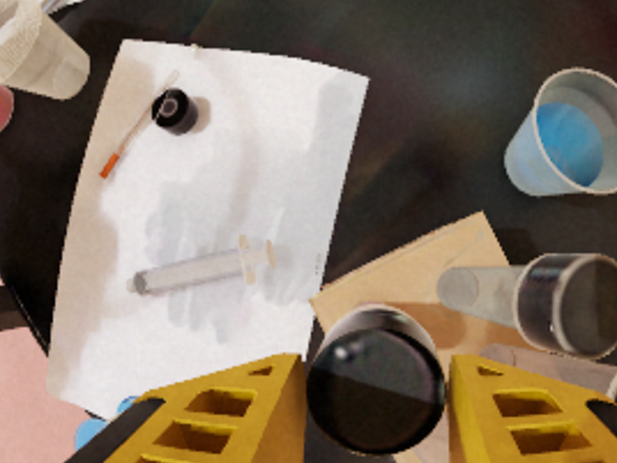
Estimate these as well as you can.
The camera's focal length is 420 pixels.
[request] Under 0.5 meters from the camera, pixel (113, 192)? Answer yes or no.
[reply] yes
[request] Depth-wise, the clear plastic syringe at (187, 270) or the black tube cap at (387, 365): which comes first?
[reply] the black tube cap
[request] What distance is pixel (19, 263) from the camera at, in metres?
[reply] ~0.320 meters
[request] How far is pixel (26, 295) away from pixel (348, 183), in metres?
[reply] ~0.294 meters
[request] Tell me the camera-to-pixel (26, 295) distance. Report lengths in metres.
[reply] ~0.317 meters
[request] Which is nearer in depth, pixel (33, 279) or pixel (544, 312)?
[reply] pixel (544, 312)
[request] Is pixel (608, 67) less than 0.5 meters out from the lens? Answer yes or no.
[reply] yes
